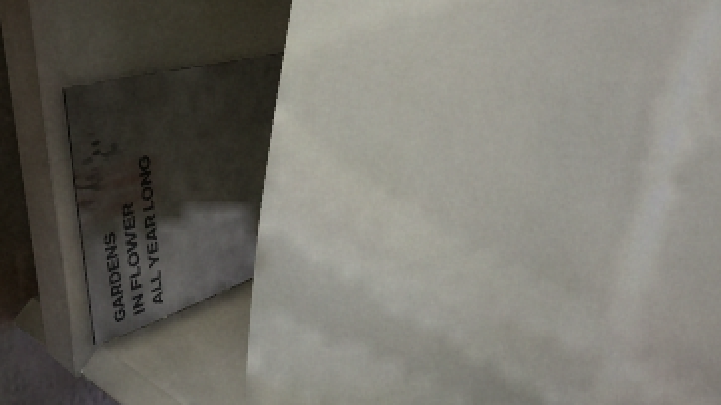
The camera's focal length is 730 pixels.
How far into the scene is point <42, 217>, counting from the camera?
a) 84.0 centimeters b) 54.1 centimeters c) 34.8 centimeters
b
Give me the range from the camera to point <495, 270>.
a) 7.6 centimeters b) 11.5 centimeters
b
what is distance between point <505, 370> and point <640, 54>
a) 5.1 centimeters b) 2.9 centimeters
a
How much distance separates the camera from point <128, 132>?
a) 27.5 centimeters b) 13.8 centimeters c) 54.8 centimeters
c
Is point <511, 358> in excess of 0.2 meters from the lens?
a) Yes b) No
b
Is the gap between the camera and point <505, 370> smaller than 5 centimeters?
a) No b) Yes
a
